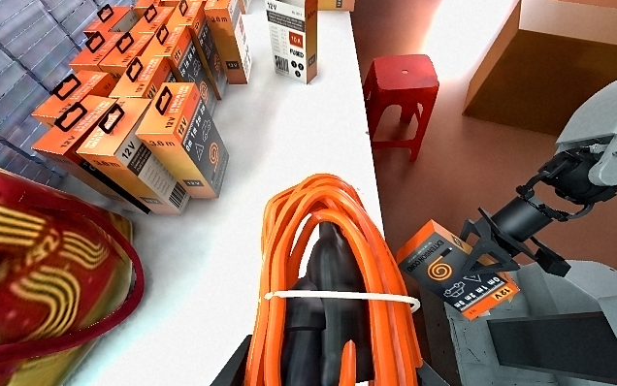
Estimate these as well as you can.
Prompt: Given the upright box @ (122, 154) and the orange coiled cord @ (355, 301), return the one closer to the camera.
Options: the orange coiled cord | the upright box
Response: the orange coiled cord

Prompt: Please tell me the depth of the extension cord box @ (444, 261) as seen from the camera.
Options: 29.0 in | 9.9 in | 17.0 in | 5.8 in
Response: 17.0 in

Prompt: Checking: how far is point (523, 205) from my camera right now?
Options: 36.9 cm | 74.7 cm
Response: 36.9 cm

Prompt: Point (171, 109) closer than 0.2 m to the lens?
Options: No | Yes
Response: No

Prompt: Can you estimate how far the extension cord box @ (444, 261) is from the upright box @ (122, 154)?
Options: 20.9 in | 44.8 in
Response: 20.9 in

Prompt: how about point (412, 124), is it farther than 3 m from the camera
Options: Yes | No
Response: No

